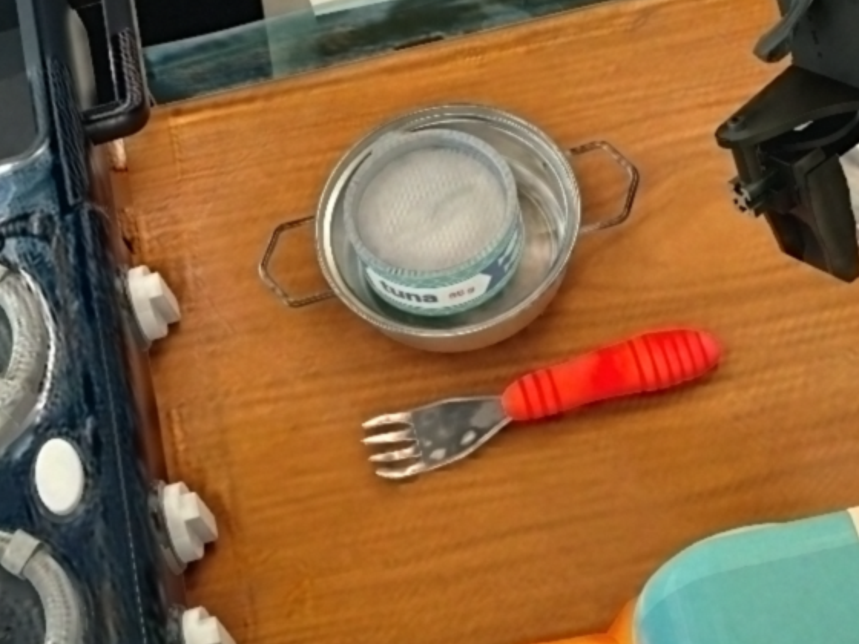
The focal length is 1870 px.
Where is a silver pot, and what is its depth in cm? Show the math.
Location: (536, 281)
Endpoints: (358, 141), (541, 311)
Span in the image = √((541 − 358)² + (311 − 141)²) = 250 px
Real span ≈ 10.0 cm
Depth = focal length × real span / span in the image = 1870 × 10.0 / 250 = 74.8 cm
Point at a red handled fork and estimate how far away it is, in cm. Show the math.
Location: (594, 374)
Endpoints: (412, 440), (720, 345)
Span in the image = √((720 − 412)² + (440 − 345)²) = 322 px
Real span ≈ 11.8 cm
Depth = focal length × real span / span in the image = 1870 × 11.8 / 322 = 68.5 cm
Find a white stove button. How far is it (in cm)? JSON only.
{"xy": [68, 477], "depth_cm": 66.0}
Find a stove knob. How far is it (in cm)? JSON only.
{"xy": [203, 629], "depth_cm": 64.0}
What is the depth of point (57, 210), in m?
0.715
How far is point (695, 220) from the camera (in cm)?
71.9
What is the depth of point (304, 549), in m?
0.681
